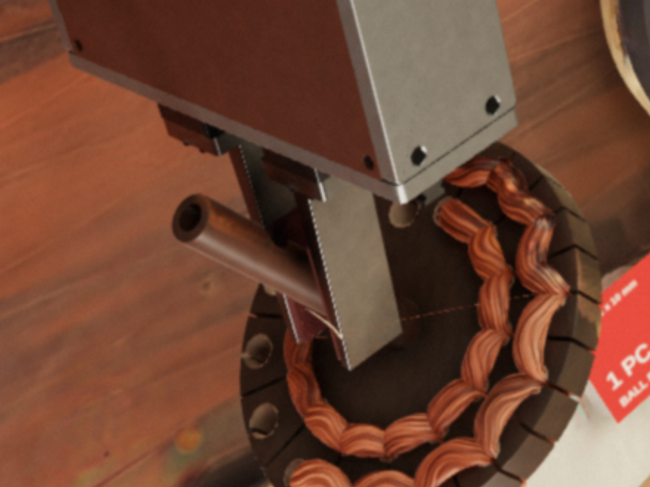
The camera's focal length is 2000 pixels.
[request] Looking at this photo, would you say the spot at pixel column 548, row 225 is nearer to the camera than the spot at pixel column 613, row 467?
[reply] Yes
[request] How far does the camera sit from the spot at pixel column 406, row 197?
[reply] About 502 millimeters
[request] Which object lies further away from the lens, the spot at pixel column 330, row 95 or the spot at pixel column 491, row 264?
[reply] The spot at pixel column 491, row 264
[request] Tell me how far it is between the spot at pixel column 178, row 40 and the spot at pixel column 548, row 225.
[reply] About 128 millimeters
[request] Looking at this photo, what's the depth of the spot at pixel column 200, row 55?
[reply] About 541 millimeters
[request] What's the camera depth reading for the spot at pixel column 178, row 40?
[reply] About 547 millimeters
[request] So how far is the spot at pixel column 491, row 264 from the spot at pixel column 330, row 95?
[reply] About 122 millimeters
